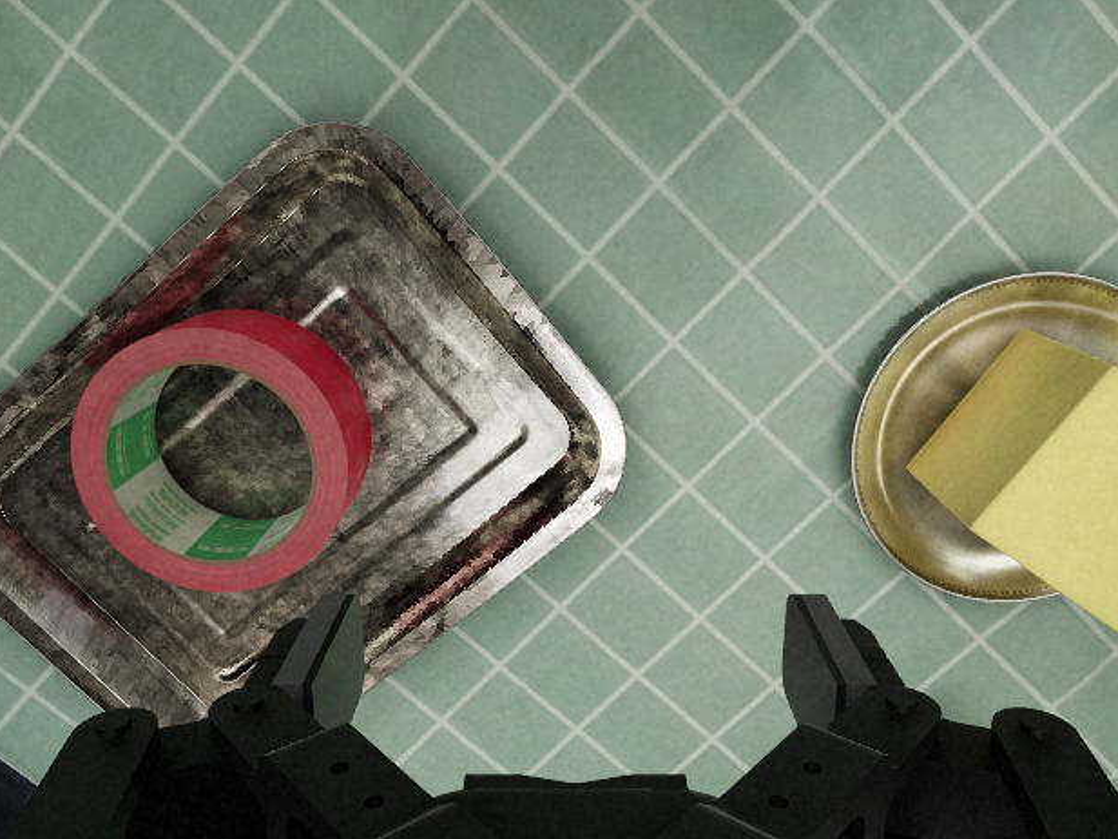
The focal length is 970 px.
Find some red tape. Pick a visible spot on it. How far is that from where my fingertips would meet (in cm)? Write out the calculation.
Where the fingertips would meet: at (573, 622), depth ≈ 20.2 cm
Red tape: at (118, 493), depth ≈ 36.0 cm
Forward = object depth - fingertip depth = 36.0 - 20.2 = 15.8 cm
Right of the fingertips ≈ -16.8 cm
Down from the fingertips ≈ -1.7 cm
Distance = sqrt(forward^2 + right^2 + down^2) = sqrt(15.8^2 + (-16.8)^2 + (-1.7)^2) = 23.1 cm
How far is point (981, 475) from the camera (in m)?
0.345
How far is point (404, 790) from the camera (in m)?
0.122
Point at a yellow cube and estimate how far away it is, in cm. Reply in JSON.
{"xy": [1051, 441], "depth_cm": 32.2}
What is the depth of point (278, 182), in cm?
35.6
